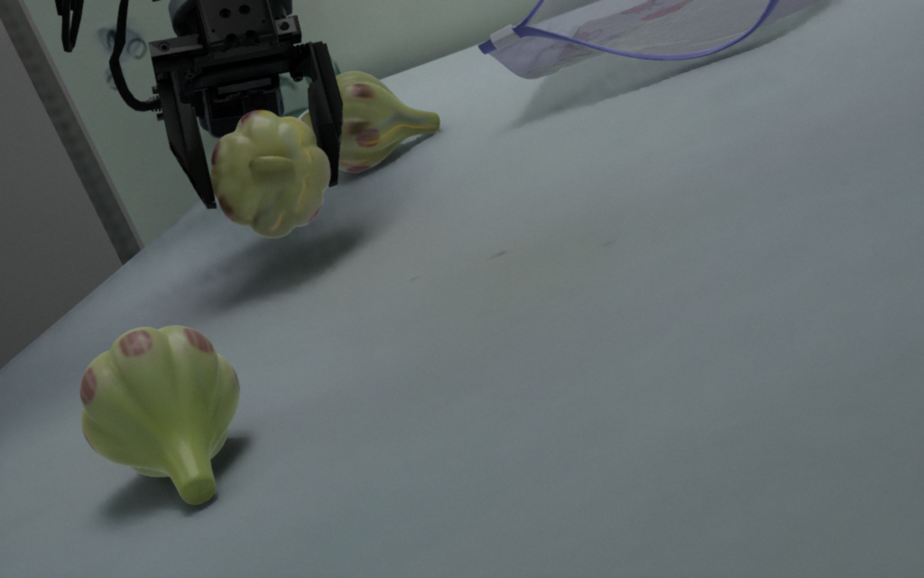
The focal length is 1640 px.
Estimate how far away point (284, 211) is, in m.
0.825
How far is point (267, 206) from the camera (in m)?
0.823
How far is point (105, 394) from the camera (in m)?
0.605
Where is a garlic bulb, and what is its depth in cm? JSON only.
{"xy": [286, 163], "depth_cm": 81.7}
